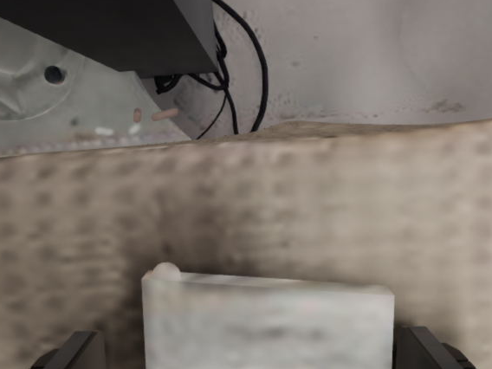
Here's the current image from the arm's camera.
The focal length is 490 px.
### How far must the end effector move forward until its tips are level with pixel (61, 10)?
28.3 centimetres

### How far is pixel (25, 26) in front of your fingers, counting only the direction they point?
32.2 centimetres

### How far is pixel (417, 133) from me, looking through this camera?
14.5 centimetres

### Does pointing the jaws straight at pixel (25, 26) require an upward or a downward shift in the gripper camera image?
up

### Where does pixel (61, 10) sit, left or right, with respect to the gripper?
left

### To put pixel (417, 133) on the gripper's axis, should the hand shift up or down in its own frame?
up

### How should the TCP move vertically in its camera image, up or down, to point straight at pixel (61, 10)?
up

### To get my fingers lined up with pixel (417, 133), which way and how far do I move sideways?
4.9 centimetres to the right

